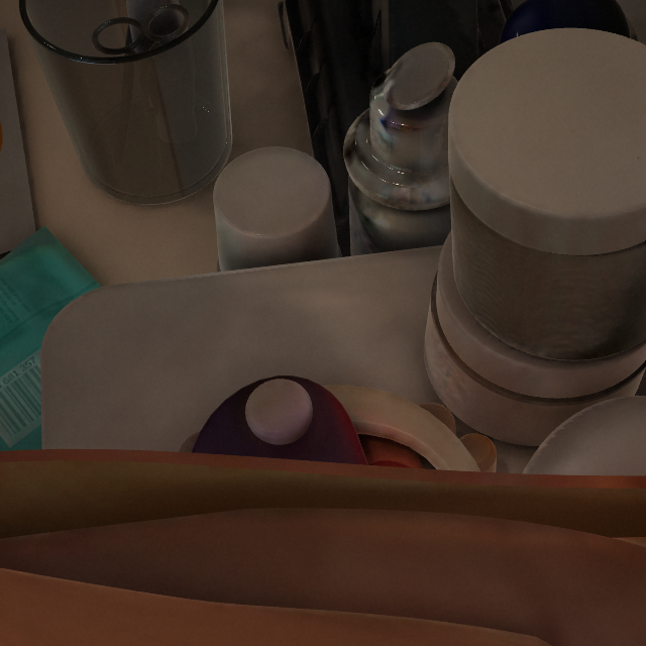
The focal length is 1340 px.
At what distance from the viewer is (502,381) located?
1.182ft

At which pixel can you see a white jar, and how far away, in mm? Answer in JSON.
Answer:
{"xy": [556, 295], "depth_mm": 325}

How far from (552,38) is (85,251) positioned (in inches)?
11.29

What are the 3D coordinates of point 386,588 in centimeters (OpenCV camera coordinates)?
(0.7, 3.1, 15.7)

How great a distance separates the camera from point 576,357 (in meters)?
0.346

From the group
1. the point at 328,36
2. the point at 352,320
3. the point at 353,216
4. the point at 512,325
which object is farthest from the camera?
the point at 328,36

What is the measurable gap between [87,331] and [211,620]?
0.303m

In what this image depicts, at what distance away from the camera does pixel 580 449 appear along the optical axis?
347 millimetres

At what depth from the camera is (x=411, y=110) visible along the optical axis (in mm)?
403

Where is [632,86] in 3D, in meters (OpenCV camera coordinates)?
(0.074, -0.056, 0.320)

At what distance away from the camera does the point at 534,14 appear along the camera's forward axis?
1.299 ft

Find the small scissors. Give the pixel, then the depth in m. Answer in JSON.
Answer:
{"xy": [143, 28], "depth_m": 0.488}

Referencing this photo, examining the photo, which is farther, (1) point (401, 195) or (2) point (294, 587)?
(1) point (401, 195)

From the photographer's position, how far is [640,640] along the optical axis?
153mm

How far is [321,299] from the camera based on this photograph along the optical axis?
0.421 meters

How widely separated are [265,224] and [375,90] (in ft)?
0.181

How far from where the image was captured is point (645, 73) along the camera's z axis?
32.2 centimetres

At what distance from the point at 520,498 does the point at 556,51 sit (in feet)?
0.585

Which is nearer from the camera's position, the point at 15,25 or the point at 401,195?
the point at 401,195
